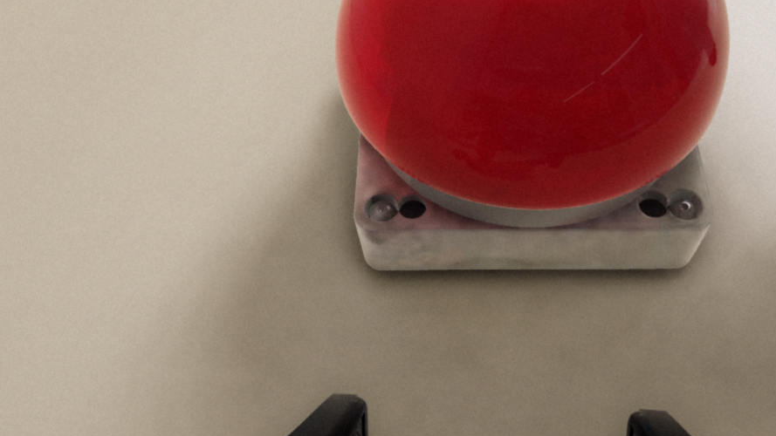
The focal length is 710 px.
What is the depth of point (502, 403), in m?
0.168
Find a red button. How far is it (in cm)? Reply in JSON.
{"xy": [486, 81], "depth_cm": 13.3}
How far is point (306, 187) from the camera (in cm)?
20.0
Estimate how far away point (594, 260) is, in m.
0.178
